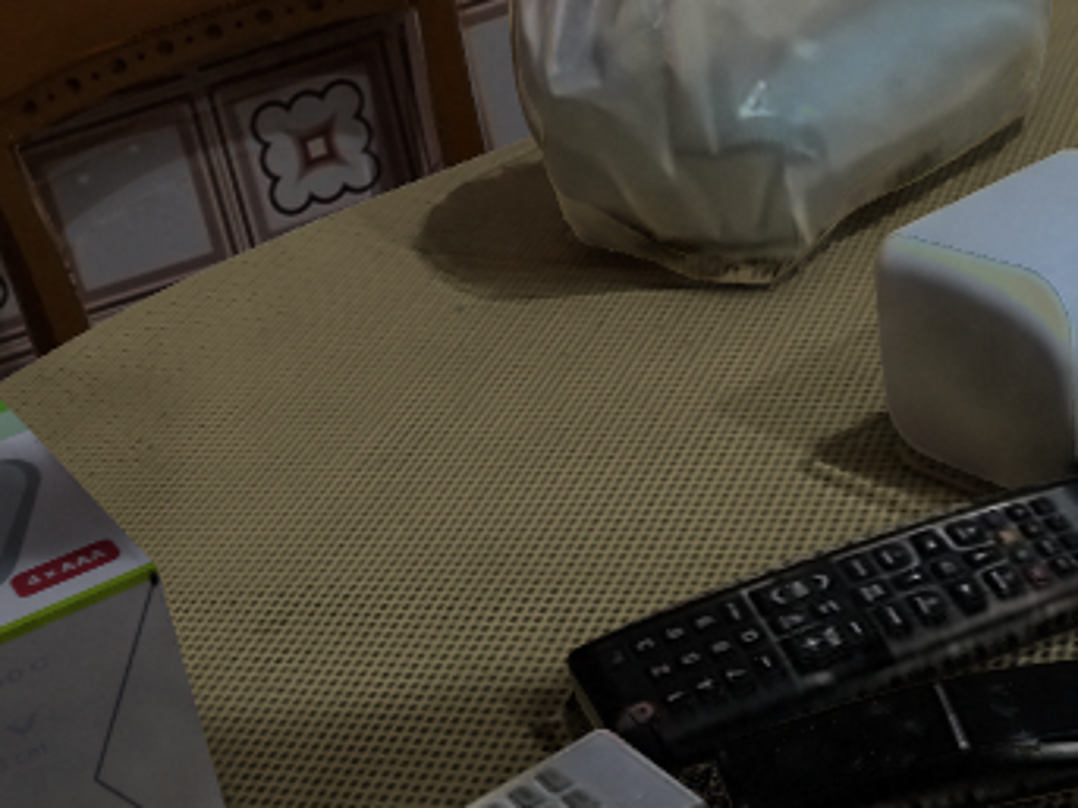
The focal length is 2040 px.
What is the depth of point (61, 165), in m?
1.534
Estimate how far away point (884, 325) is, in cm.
63.8
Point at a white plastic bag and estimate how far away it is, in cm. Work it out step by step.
Location: (825, 86)
Opposite edges: (512, 62), (1043, 62)
Size in pixels = 1043 − 512 = 531 px
Real size ≈ 21.7 cm
Distance from the camera = focal length × real size ÷ size in pixels = 2040 × 21.7 ÷ 531 = 83.4 cm
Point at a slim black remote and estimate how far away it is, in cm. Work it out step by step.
Location: (969, 740)
Opposite edges: (995, 669), (1023, 801)
Size in pixels = √((1023 − 995)² + (801 − 669)²) = 135 px
Real size ≈ 3.5 cm
Distance from the camera = focal length × real size ÷ size in pixels = 2040 × 3.5 ÷ 135 = 52.9 cm
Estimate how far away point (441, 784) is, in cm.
56.4
